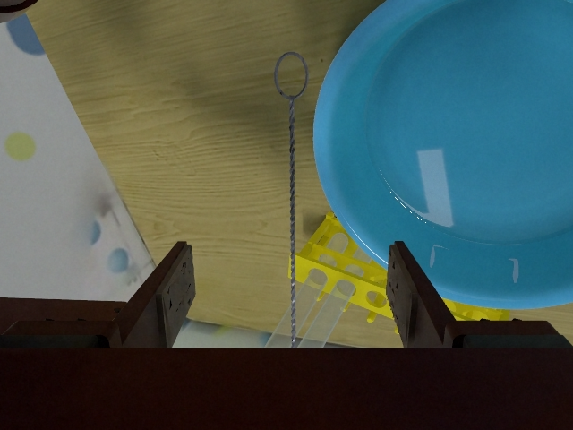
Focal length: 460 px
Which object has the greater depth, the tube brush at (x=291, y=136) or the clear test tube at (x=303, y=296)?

clear test tube

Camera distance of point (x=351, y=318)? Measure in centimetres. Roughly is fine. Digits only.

61

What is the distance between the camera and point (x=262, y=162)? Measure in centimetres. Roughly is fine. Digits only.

54

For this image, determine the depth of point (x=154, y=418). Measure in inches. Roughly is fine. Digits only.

3

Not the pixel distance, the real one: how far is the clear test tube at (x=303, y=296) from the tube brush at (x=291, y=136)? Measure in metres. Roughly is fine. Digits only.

0.28

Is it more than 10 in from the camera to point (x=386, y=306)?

Yes.

